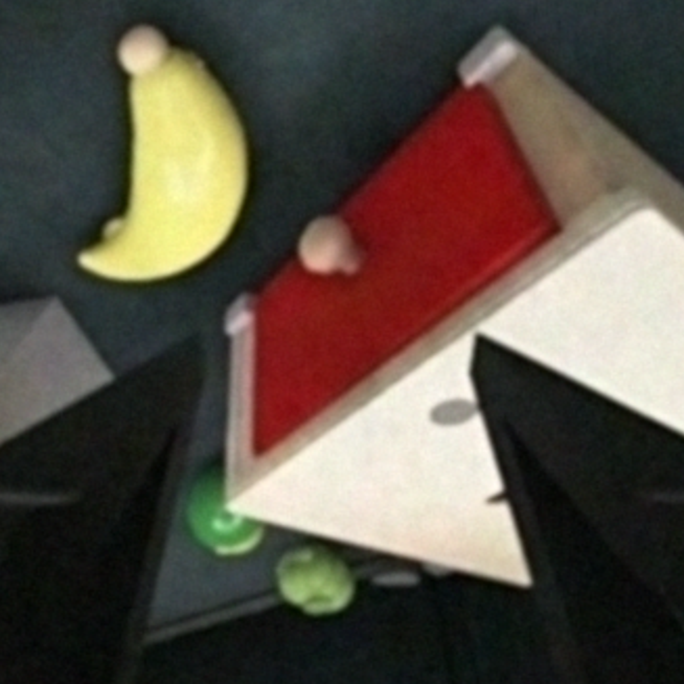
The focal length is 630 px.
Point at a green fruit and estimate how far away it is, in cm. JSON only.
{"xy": [312, 580], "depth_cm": 41.4}
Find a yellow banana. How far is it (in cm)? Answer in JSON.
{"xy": [183, 111], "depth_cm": 17.0}
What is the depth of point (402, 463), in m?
0.19
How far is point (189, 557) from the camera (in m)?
0.45
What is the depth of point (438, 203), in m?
0.17
